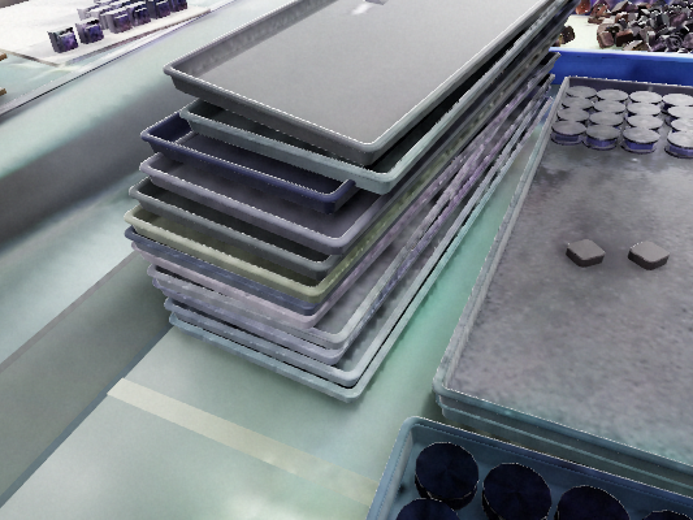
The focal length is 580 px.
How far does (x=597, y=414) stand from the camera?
0.999ft

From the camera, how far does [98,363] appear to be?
369 mm

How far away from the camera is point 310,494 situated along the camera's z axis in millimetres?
295

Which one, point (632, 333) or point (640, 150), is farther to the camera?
point (640, 150)

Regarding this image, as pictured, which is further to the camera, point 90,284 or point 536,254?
point 90,284

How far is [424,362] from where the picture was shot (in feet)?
1.188

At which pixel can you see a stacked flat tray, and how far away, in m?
[170,238], 0.328 m

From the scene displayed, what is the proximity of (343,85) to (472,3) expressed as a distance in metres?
0.163

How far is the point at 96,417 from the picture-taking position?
0.339 metres

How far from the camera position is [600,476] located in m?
0.259

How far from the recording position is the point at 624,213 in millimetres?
444

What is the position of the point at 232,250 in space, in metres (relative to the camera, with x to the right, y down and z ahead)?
(-0.068, -0.006, 0.336)

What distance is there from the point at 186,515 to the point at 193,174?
19.4cm

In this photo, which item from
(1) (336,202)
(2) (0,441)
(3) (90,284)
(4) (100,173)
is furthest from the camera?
(4) (100,173)

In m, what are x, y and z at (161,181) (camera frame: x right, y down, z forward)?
(-0.110, -0.047, 0.337)

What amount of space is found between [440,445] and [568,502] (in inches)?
2.32

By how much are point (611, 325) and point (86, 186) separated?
0.483 meters

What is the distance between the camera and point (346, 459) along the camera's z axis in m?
0.310
